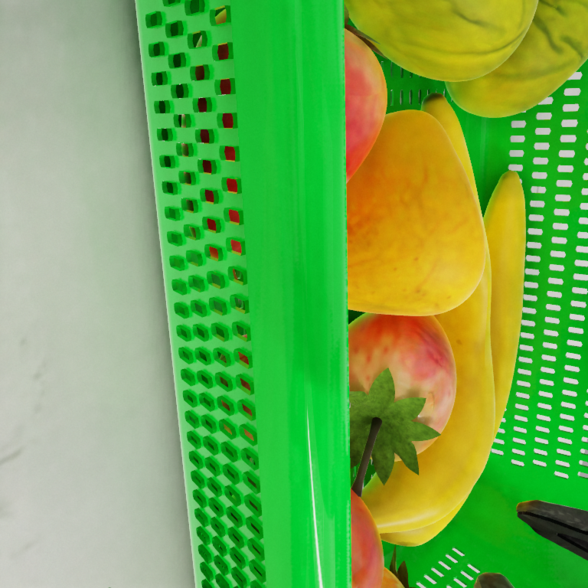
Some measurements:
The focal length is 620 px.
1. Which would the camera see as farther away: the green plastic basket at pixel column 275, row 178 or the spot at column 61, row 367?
the spot at column 61, row 367
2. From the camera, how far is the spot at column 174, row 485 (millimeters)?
228 millimeters
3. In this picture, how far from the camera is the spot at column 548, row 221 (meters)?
0.314 meters
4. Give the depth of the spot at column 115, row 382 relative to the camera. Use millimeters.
202 millimeters
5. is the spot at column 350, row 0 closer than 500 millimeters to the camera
yep
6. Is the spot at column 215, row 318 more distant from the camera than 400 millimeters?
nope
